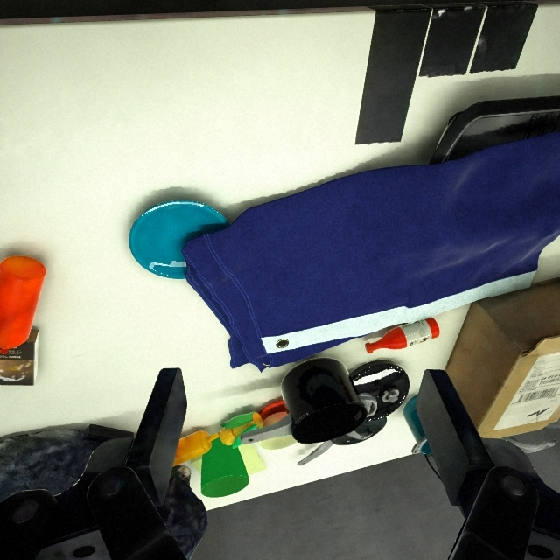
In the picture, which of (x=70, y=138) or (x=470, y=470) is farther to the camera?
(x=70, y=138)

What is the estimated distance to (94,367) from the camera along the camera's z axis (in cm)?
48.0

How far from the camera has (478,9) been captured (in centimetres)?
32.0

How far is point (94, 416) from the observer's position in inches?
21.33

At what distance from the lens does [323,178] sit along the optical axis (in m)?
0.39

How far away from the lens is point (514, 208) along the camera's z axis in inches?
17.38

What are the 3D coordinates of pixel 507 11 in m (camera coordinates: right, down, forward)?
(0.193, -0.228, 0.327)

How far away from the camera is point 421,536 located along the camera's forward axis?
40.37 inches

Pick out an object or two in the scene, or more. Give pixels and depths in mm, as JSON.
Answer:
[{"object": "black saucepan", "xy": [325, 416], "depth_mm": 619}, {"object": "yellow-orange bottle", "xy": [191, 451], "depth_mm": 608}, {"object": "blue cloth", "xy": [262, 263], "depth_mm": 427}]

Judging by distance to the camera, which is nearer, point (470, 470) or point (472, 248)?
point (470, 470)

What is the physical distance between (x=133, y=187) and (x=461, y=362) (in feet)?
1.89

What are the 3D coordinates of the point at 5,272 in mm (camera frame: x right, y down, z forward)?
(-237, -6, 333)

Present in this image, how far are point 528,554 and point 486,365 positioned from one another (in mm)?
551

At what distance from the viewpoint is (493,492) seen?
0.09 m

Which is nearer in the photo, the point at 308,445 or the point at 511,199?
the point at 511,199

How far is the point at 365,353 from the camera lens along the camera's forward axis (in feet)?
2.01

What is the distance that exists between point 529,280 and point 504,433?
0.28 m

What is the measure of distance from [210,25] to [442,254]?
33.9cm
